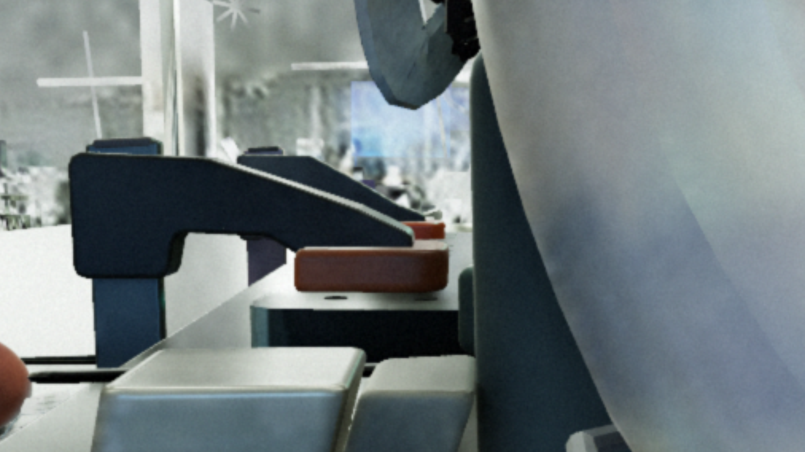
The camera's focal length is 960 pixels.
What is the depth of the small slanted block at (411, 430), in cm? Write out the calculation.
Real span ≈ 1.5 cm
Opposite edges: (353, 414), (459, 445)
Span in pixels = √((459 - 353)² + (445 - 414)²) = 110 px
Distance from the camera = focal length · real span / span in pixels = 960 · 1.5 / 110 = 13.1 cm
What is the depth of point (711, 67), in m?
0.080
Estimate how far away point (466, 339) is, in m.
0.211
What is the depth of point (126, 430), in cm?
12.4
